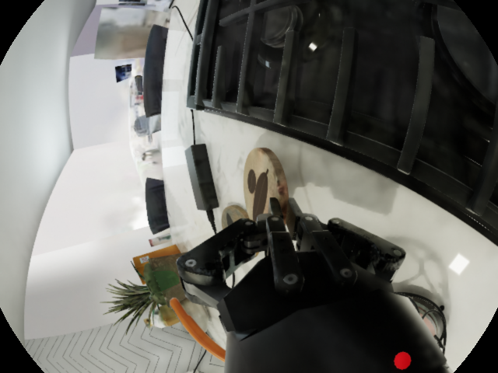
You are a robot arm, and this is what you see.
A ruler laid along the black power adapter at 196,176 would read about 12.5 cm.
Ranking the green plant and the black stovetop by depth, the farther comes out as the green plant.
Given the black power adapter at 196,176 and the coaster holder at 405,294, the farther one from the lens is the black power adapter.
